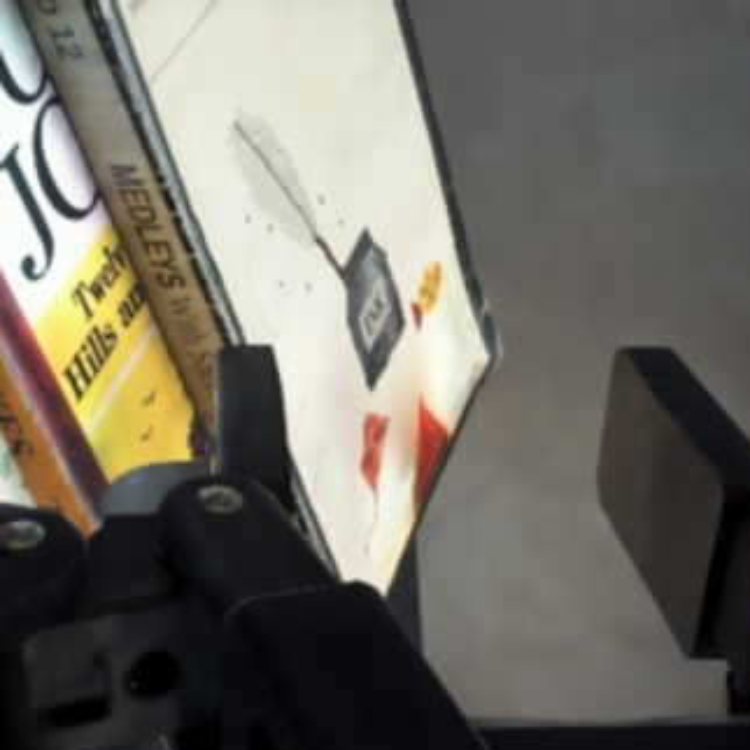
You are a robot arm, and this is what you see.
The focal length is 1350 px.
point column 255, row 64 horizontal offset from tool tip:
Left: 0.8 in.
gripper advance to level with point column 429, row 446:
5.5 in.
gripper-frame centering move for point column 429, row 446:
Right: 1.1 in and down: 3.0 in.
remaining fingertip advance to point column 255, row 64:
3.6 in.
